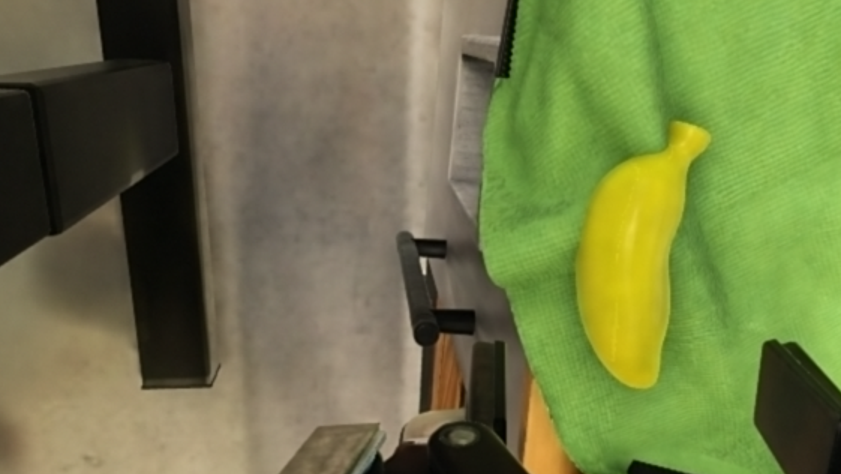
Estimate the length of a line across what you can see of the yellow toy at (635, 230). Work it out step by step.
Physical size ≈ 7.5 cm
Edges: (605, 367), (652, 154)
Apparent size = √((652 − 605)² + (367 − 154)²) = 218 px
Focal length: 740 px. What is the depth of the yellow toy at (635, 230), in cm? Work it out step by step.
Distance from the camera = focal length × physical size / apparent size = 740 × 7.5 / 218 = 25.5 cm
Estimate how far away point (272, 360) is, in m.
0.877
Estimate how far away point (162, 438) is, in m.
0.888
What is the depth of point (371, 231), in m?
0.845
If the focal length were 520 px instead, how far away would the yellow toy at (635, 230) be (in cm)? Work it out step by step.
Distance from the camera = focal length × physical size / apparent size = 520 × 7.5 / 218 = 17.9 cm
